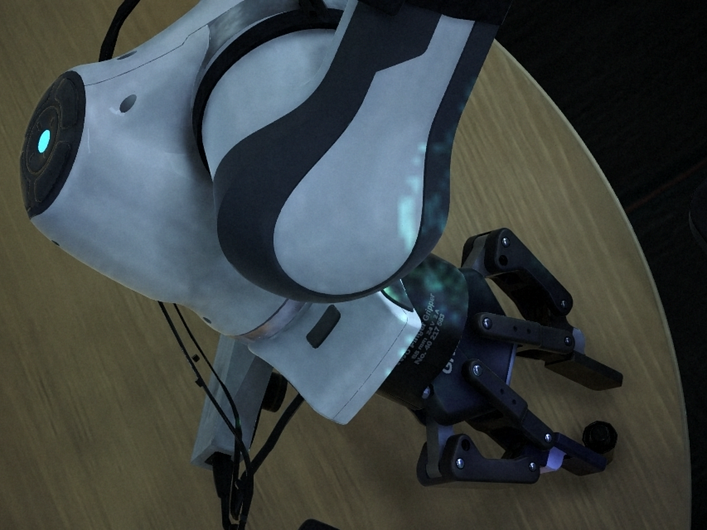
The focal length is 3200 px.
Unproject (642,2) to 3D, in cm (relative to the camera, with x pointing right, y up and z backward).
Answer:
(23.1, 21.0, -256.0)

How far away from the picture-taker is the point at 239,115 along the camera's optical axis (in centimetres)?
139.2

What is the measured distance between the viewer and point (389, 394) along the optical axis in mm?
1565

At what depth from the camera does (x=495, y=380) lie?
158.7 centimetres

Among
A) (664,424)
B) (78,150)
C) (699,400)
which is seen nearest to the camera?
(78,150)

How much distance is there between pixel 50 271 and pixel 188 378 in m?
0.10

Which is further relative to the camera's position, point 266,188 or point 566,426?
point 566,426

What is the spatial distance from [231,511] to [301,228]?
0.787ft

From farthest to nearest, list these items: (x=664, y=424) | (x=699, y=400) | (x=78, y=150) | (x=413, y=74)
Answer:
(x=699, y=400) > (x=664, y=424) > (x=78, y=150) > (x=413, y=74)

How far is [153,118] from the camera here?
1446 millimetres

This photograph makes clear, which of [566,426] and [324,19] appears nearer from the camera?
[324,19]

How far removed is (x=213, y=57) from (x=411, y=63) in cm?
12.7

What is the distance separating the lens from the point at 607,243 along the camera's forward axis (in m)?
1.72

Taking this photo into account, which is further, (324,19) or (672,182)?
(672,182)

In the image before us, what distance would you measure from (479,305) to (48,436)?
0.845 feet

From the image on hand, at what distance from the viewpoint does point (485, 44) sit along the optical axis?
4.426 ft

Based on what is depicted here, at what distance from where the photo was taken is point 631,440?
167.7 centimetres

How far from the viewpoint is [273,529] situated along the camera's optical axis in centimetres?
167.1

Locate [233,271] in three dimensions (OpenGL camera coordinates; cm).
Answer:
(-5.6, -0.3, -148.2)

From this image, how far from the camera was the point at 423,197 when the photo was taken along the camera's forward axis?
137.6cm

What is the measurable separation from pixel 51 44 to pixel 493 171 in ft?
0.86

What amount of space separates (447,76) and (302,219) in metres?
0.09

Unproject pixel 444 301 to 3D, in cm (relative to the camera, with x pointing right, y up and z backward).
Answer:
(4.4, -1.7, -154.9)
